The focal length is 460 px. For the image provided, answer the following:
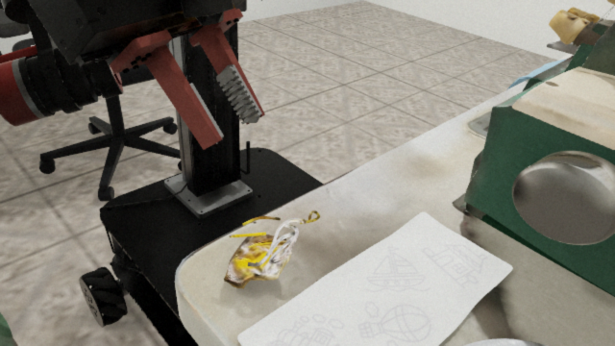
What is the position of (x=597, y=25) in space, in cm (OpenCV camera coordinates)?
(25.3, -12.9, 40.3)

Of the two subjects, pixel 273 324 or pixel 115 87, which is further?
pixel 115 87

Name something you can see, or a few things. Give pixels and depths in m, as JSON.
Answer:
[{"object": "thread scraps", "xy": [261, 250], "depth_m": 0.352}, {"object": "black office chair", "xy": [116, 125], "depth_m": 1.794}]

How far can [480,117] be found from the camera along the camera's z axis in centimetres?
61.6

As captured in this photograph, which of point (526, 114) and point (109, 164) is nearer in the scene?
point (526, 114)

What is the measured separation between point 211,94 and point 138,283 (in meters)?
0.535

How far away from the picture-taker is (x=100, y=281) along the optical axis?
46.28 inches

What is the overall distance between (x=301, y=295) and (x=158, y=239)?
32.94 inches

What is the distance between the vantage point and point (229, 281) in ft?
1.114

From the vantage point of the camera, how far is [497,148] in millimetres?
391

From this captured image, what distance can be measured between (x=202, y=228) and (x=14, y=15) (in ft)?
2.374

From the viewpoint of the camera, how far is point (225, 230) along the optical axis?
1.143 metres

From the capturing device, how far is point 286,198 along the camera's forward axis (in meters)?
1.267

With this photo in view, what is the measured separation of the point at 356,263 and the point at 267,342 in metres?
0.102

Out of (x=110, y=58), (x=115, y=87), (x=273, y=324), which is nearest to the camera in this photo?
(x=110, y=58)

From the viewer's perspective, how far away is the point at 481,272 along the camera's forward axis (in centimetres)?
37.5

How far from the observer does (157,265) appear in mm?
1030

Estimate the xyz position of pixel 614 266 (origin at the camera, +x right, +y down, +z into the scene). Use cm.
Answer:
(23.2, 7.1, 34.9)
